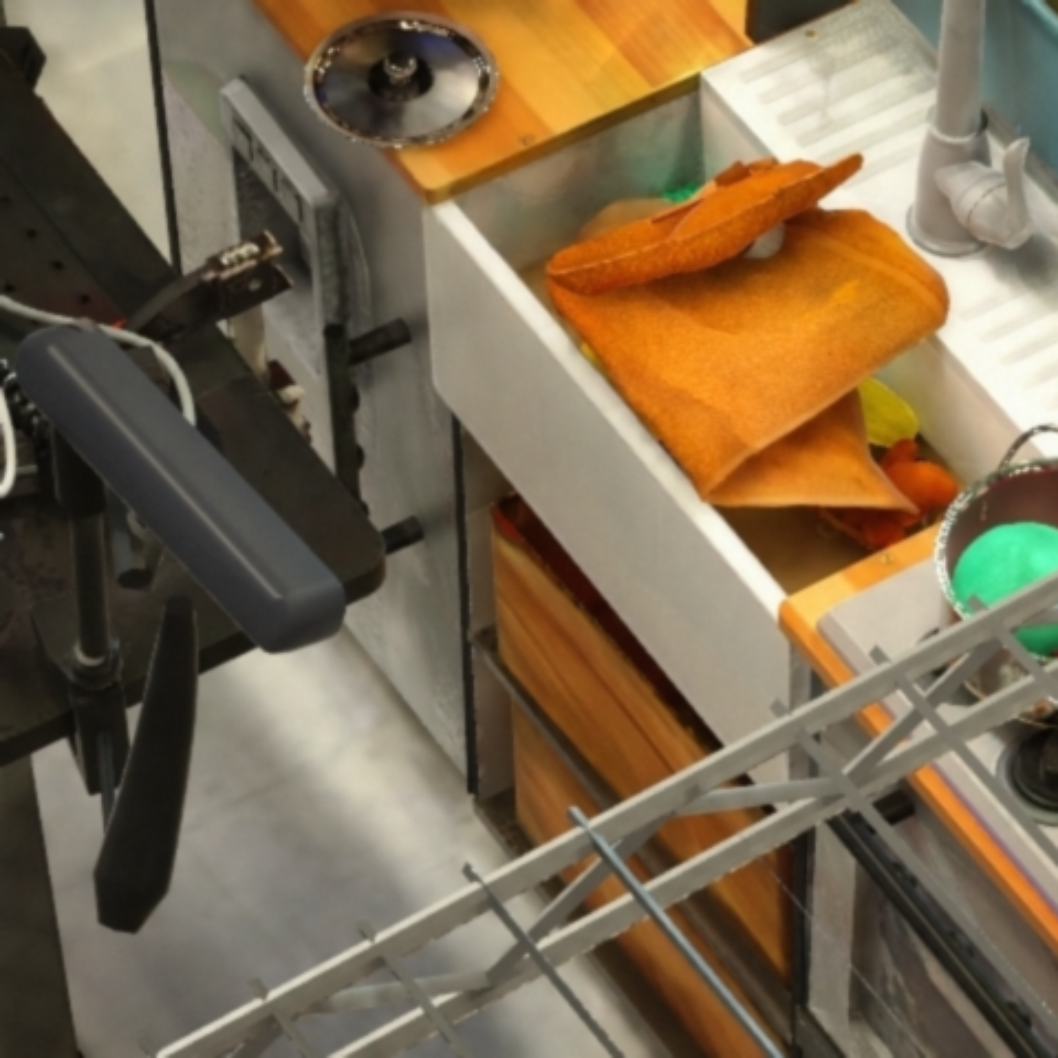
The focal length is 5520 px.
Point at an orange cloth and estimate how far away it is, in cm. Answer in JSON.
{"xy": [686, 292], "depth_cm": 273.9}
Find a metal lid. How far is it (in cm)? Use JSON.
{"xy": [389, 93], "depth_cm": 285.7}
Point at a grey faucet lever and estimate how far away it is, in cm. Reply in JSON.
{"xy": [1001, 217], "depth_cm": 273.6}
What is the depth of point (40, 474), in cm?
251.1
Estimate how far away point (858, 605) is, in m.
2.625
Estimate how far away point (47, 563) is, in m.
2.477
